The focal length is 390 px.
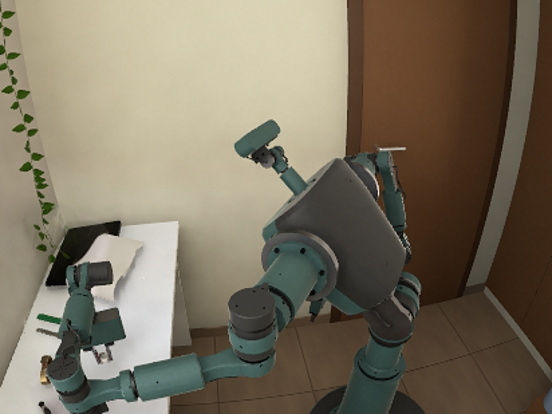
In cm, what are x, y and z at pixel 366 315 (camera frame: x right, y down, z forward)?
(22.6, 26.4, 92.1)

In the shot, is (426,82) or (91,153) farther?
(426,82)

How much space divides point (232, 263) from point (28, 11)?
1.417 meters

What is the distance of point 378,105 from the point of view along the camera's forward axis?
1.563 m

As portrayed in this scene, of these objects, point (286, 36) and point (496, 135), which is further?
point (496, 135)

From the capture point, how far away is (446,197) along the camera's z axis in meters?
1.859

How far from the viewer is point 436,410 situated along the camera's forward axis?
62.34 inches

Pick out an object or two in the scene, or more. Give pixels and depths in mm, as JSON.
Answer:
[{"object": "black closed laptop", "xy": [83, 235], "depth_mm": 1499}]

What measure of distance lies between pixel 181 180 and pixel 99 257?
467 millimetres

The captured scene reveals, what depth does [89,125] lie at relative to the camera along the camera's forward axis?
1.394 meters

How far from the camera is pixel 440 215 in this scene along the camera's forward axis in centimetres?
190.2

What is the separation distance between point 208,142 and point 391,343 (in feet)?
3.344

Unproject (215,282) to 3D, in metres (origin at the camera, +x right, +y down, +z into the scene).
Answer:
(-0.293, 0.367, 1.865)

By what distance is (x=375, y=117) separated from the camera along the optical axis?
1.586 meters

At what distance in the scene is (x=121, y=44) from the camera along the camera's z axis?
1.278 metres

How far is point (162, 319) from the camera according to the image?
1136 millimetres

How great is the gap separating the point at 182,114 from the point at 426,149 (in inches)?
42.89

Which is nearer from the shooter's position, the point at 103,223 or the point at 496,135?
the point at 103,223
